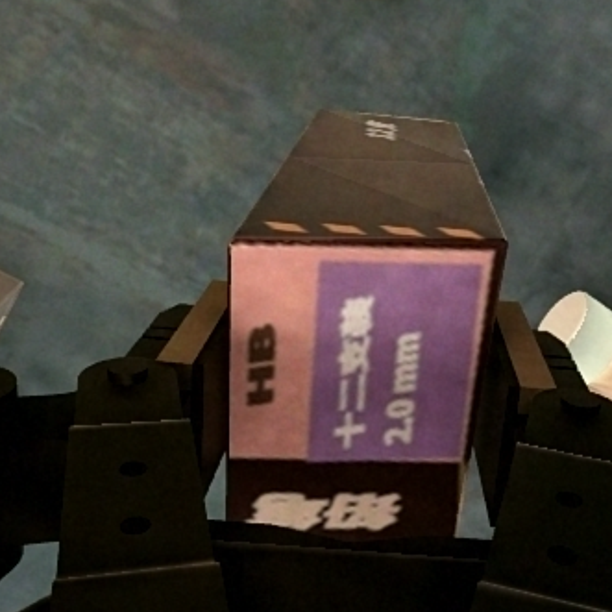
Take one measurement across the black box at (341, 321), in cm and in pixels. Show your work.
True size ~ 3.9 cm
Edges: (227, 301), (489, 347)
Size in the image = sqrt((489 - 227)**2 + (347 - 301)**2) = 266 px
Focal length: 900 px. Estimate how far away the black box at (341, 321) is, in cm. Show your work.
Distance = focal length * true size / size in the image = 900 * 3.9 / 266 = 13.2 cm
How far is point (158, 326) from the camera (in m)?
0.142
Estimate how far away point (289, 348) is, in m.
0.135
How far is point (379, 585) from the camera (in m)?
0.080
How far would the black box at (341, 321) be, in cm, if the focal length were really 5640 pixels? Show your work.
Distance = focal length * true size / size in the image = 5640 * 3.9 / 266 = 82.7 cm
